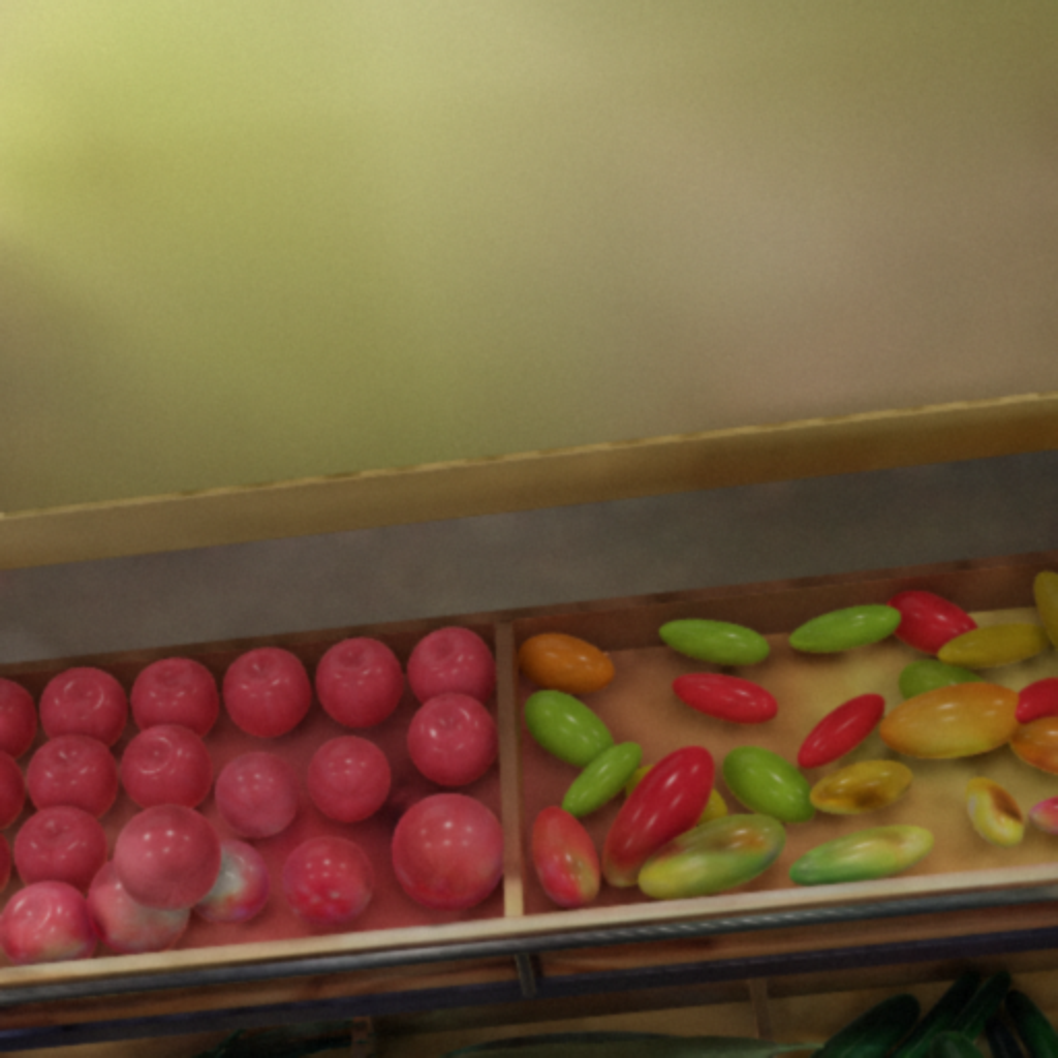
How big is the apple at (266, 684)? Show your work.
Actual size ≈ 7.7 cm
Opposite edges: (266, 648), (266, 737)
Size in pixels = 737 − 648 = 89 px
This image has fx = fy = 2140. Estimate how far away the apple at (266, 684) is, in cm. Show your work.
Depth = focal length × actual size / size in pixels = 2140 × 7.7 / 89 = 185.1 cm
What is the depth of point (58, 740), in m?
1.819
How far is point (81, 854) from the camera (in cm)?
173.9
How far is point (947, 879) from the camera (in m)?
1.629
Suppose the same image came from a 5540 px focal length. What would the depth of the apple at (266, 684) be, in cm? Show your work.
Depth = focal length × actual size / size in pixels = 5540 × 7.7 / 89 = 479.3 cm
